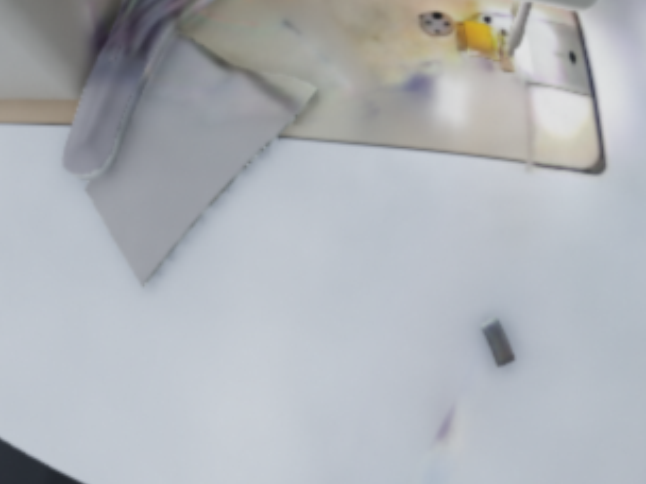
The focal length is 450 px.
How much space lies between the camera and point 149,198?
0.26m

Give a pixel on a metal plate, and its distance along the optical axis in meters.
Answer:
(557, 39), 0.272 meters

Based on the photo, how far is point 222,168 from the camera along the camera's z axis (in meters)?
0.26

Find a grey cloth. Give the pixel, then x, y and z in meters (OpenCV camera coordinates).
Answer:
(190, 164), at (-0.082, -0.048, 0.266)

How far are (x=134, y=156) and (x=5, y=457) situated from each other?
1197 millimetres

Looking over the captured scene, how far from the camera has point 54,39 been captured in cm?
24.3

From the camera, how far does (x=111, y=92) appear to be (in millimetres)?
275

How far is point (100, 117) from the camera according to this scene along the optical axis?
0.27 meters

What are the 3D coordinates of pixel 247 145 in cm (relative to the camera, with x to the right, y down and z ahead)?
(-4.6, -5.9, 26.6)

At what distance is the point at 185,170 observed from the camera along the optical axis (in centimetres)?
26.5

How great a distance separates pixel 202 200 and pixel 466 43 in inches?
8.01

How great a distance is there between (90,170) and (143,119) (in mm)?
51

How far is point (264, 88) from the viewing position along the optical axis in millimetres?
276

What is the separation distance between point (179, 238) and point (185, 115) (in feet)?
0.28

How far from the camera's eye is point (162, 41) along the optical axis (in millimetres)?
292

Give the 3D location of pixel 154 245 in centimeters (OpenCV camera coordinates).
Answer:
(-10.0, 0.3, 25.3)
